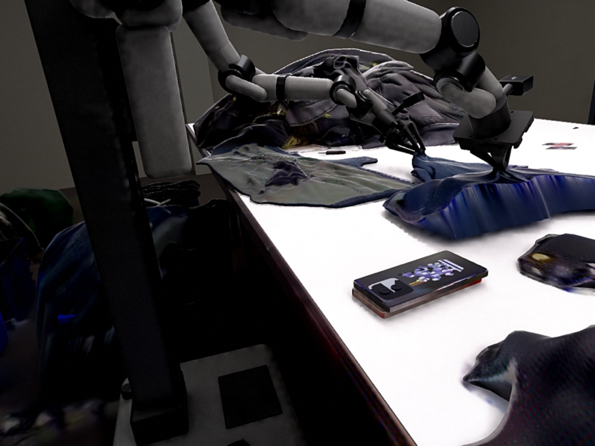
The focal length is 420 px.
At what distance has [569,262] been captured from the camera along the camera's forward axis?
545 mm

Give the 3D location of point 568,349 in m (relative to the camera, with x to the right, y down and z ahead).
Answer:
(0.213, 0.100, 0.332)

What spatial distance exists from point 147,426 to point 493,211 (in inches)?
36.25

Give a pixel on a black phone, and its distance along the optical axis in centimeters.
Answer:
[440,277], 53.4 centimeters

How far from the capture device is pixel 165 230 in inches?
61.45

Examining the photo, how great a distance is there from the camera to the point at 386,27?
0.509m

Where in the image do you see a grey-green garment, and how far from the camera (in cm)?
(321, 184), 97.8 cm

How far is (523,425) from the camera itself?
316 mm

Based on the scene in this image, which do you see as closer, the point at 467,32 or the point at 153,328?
the point at 467,32

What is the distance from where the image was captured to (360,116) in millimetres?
1073

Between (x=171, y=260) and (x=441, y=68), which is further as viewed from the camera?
(x=171, y=260)

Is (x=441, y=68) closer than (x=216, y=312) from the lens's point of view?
Yes

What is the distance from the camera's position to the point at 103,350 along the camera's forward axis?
1424mm

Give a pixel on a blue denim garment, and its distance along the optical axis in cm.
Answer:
(443,202), 66.5 cm

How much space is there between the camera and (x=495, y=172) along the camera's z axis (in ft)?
2.320

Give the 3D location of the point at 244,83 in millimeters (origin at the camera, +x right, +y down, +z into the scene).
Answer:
(-136, -358, 1081)

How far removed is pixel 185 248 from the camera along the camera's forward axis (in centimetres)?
157.6

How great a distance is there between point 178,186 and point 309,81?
1825 millimetres

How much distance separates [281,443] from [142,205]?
0.652 meters

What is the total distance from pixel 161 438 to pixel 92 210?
59.9 centimetres
